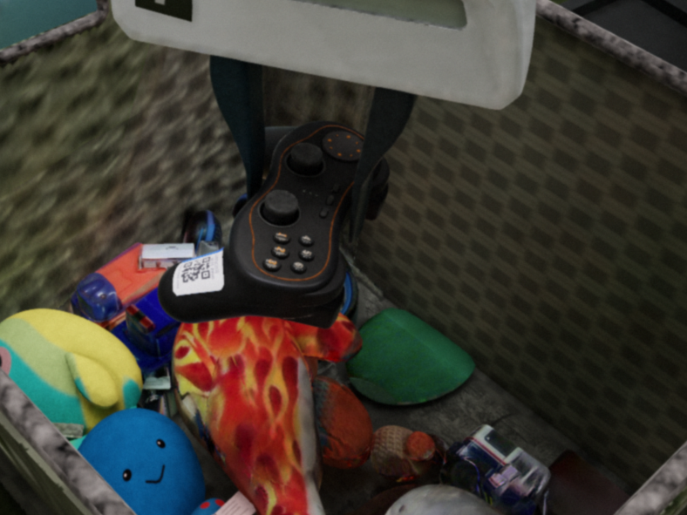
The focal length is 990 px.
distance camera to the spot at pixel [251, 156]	0.517 m
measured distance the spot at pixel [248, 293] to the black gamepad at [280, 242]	0.031 m
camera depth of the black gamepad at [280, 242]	0.498 m
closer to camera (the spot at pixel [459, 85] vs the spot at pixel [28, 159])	The spot at pixel [459, 85]
